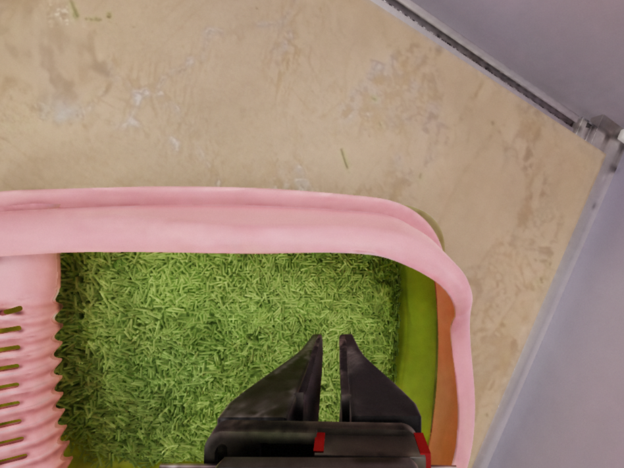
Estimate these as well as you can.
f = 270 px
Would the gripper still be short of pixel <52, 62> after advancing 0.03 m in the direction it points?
Yes
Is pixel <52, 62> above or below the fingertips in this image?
Above
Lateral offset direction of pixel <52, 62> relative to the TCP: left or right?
Left
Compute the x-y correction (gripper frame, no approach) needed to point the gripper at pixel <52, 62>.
Left: 0.241 m, then up: 0.222 m
